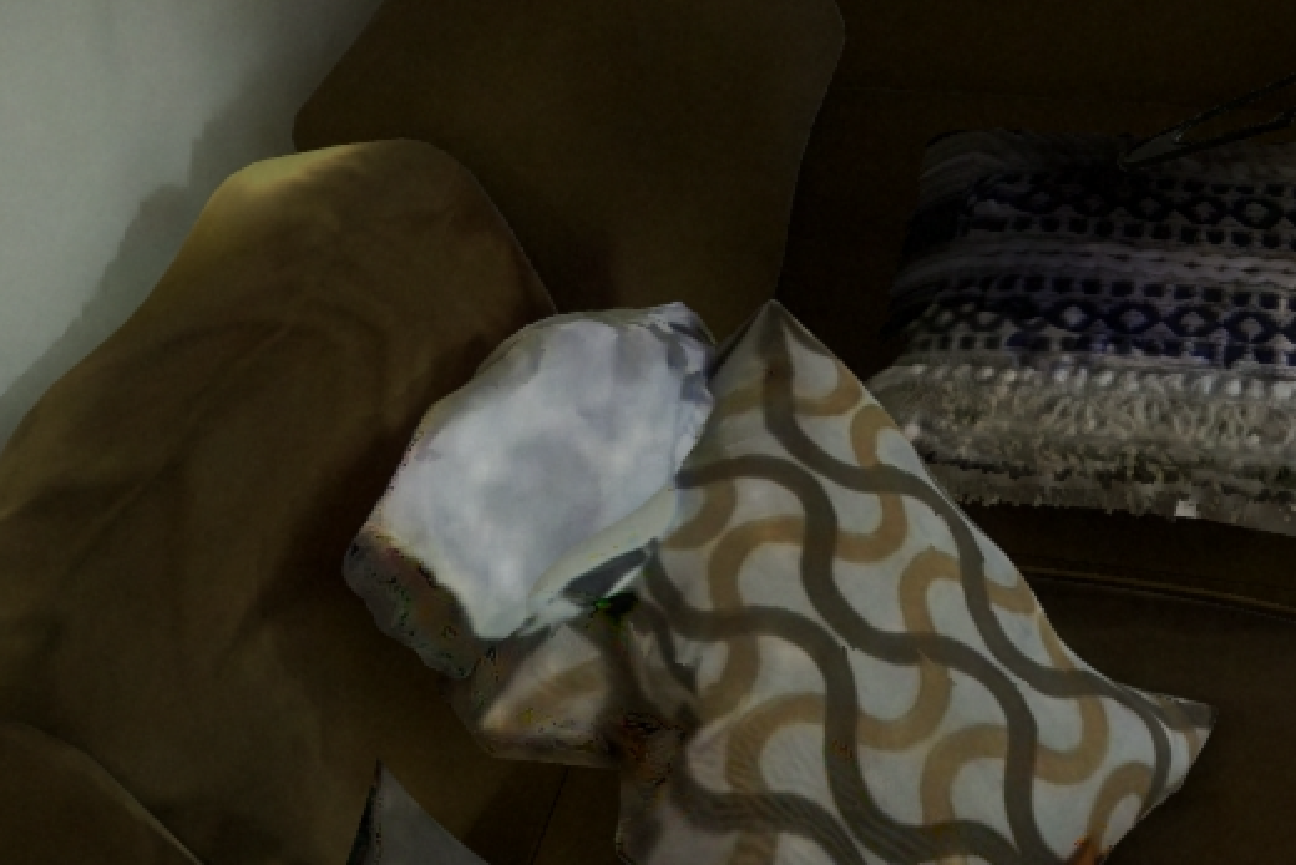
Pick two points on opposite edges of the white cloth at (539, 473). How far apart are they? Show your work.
Real span ≈ 13.7 cm
Edge pixels: (458, 389), (597, 533)
Apparent span = √((597 - 458)² + (533 - 389)²) = 200 px
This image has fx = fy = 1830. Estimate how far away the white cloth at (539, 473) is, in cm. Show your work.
Depth = focal length · real span / apparent span = 1830 · 13.7 / 200 = 125.4 cm
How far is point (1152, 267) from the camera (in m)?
1.51
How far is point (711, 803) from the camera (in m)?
1.16
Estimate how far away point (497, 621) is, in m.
1.21
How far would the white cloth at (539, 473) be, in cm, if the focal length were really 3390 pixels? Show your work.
Depth = focal length · real span / apparent span = 3390 · 13.7 / 200 = 232.2 cm
